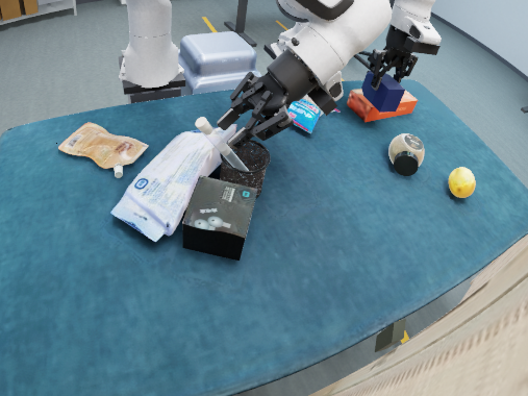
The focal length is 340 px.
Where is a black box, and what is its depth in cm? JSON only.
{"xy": [202, 230], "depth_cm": 50.9}
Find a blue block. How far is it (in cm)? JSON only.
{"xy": [386, 93], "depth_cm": 72.5}
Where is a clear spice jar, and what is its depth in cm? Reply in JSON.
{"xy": [398, 143], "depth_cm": 72.4}
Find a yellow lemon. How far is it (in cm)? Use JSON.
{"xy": [459, 179], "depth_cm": 66.1}
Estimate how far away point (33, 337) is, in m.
0.422
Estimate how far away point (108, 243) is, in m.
0.553
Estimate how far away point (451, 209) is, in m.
0.670
